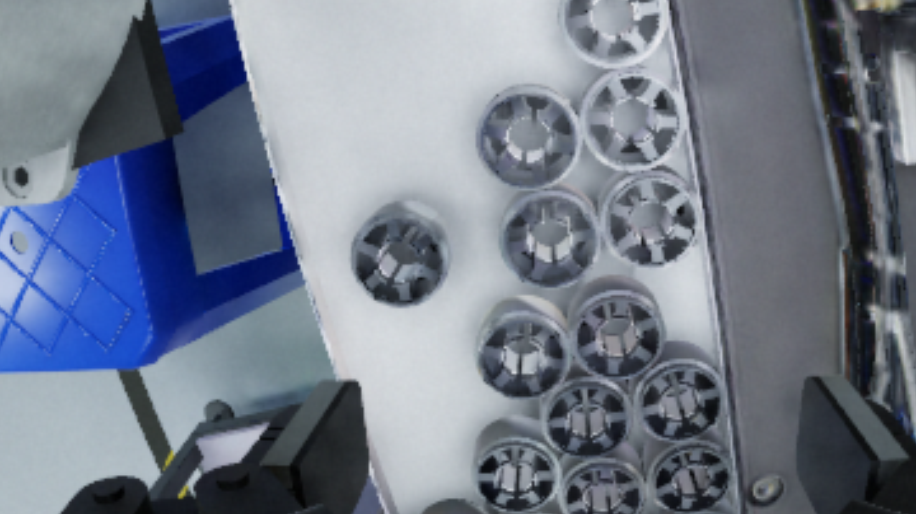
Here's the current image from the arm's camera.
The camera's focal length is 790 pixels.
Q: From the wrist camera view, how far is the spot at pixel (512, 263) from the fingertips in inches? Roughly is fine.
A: 5in.
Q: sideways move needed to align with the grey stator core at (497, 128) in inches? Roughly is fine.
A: 1in left.
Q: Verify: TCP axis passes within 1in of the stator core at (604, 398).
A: No.
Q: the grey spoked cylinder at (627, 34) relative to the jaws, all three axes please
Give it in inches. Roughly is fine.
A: 1in right, then 3in up, then 5in forward.
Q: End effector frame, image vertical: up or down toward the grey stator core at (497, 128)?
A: Up.
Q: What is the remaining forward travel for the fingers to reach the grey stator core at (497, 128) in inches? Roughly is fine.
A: 5in.
